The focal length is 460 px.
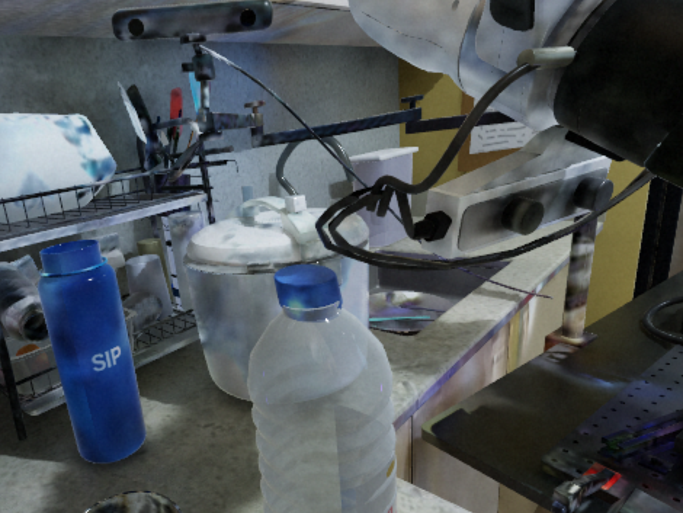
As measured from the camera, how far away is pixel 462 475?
0.939 meters

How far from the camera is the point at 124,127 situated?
2.911 ft

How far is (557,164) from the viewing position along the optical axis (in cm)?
30.8

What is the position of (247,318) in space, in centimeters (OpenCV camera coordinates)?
(-13.5, 8.4, 58.2)

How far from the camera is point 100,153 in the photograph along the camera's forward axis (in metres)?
0.682

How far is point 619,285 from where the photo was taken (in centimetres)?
162.3

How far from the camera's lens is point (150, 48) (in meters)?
0.929

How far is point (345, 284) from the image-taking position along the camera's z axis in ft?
2.038

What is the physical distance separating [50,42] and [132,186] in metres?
0.299

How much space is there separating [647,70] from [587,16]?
0.039 m

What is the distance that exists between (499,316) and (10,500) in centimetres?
83.2

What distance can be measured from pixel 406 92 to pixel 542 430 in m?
1.359

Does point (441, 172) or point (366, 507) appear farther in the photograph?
point (366, 507)

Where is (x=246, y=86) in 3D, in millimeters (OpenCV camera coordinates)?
(-272, -420, 1173)

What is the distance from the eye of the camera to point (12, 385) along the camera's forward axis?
0.526 metres

